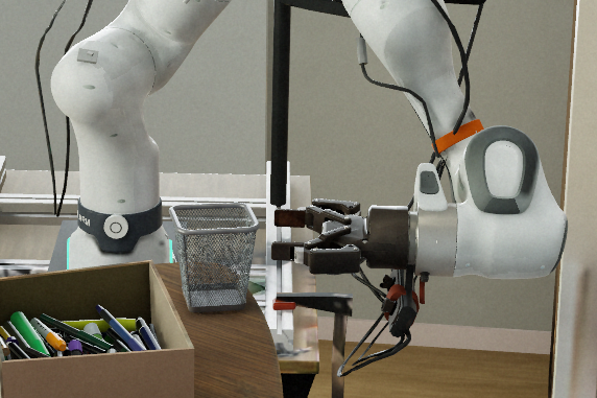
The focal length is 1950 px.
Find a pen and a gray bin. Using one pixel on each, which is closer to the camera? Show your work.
Pen: at (150, 338), depth ≈ 214.0 cm
Gray bin: at (211, 303), depth ≈ 236.4 cm
Comparison: 214.0 < 236.4
Answer: pen
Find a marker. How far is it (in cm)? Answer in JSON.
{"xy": [43, 331], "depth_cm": 213.5}
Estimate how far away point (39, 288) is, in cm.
218.0
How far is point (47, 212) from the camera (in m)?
3.171
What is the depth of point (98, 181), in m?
2.661
